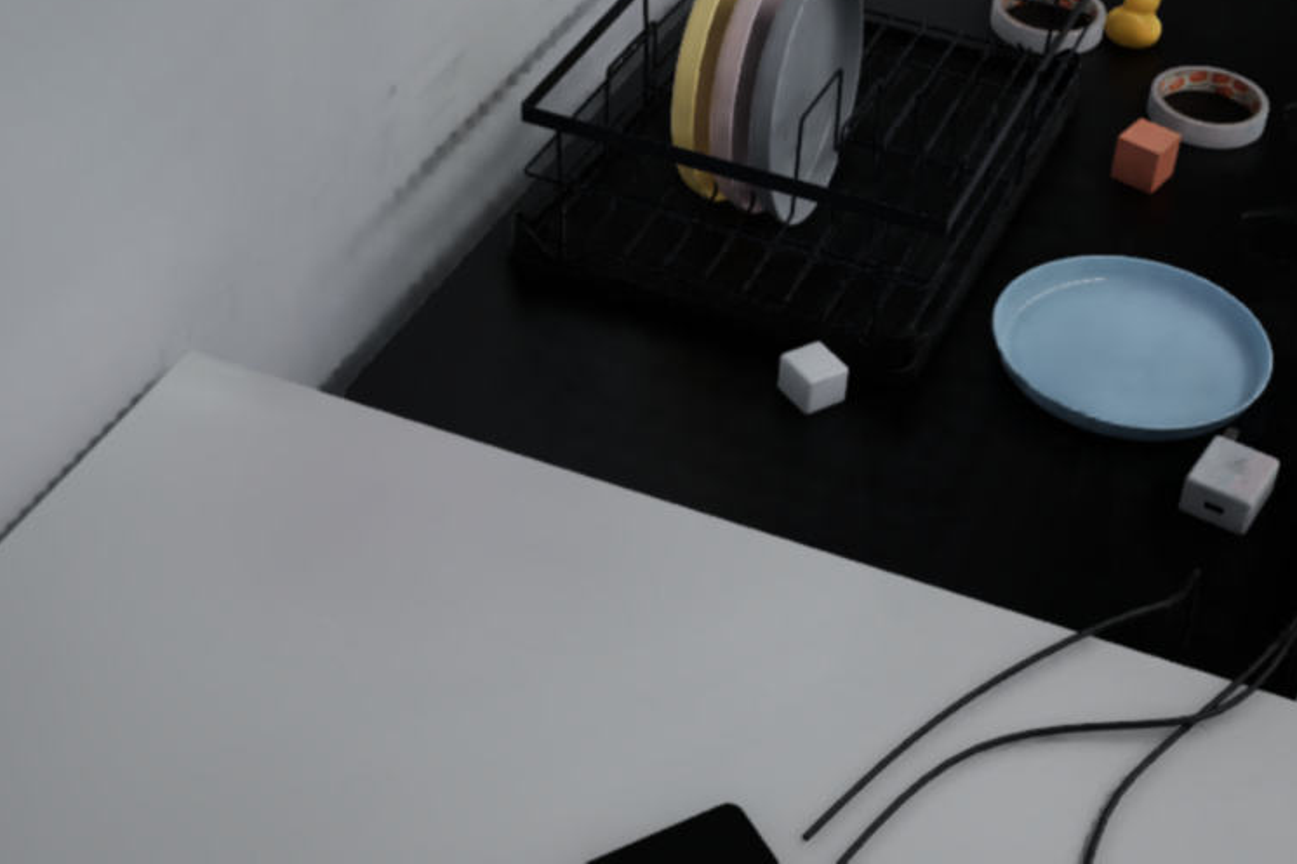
(1) Exceeds 0.02m in width: the white charger? Yes or no?
Solution: yes
